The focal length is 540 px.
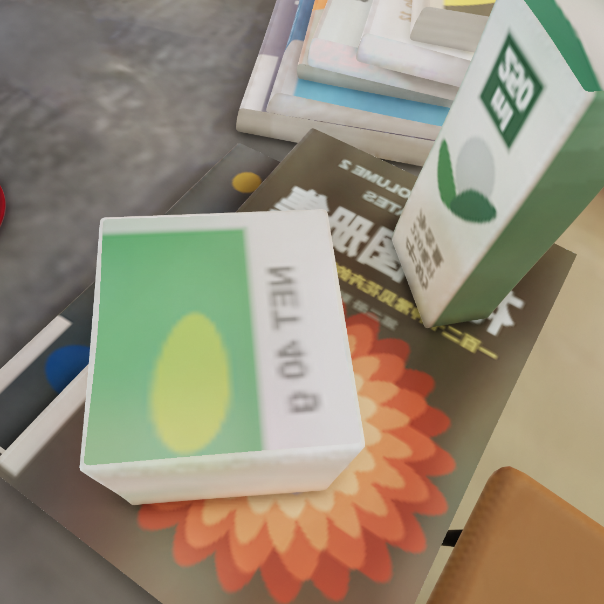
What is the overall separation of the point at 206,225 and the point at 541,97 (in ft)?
0.36

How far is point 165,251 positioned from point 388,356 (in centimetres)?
11.8

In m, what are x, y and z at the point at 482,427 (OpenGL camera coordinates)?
(0.077, -0.054, -0.233)

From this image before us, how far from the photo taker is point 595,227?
4.512 feet

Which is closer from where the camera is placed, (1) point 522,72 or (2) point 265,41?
(1) point 522,72

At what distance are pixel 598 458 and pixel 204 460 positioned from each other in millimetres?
1136

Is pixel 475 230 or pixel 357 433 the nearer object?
pixel 357 433

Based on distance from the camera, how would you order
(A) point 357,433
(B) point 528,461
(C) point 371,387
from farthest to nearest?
(B) point 528,461 > (C) point 371,387 > (A) point 357,433

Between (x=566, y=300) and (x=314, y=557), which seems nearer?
(x=314, y=557)

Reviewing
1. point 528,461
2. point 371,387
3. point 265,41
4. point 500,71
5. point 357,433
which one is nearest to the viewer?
point 357,433

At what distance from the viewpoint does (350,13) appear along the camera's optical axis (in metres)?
0.34

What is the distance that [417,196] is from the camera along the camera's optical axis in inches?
9.62

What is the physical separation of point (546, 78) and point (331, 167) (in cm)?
15.8

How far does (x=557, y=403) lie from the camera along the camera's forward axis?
111.9cm

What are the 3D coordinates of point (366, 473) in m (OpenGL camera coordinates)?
(0.026, -0.069, -0.218)

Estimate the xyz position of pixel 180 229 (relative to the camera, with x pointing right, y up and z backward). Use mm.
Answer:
(-40, 24, -177)

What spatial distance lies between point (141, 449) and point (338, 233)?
6.67 inches

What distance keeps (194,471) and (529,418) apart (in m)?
1.08

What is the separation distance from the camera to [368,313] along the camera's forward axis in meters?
0.26

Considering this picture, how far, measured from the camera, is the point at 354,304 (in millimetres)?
259

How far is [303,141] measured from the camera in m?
0.31

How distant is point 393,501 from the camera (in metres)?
0.21

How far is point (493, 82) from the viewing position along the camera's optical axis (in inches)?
7.09
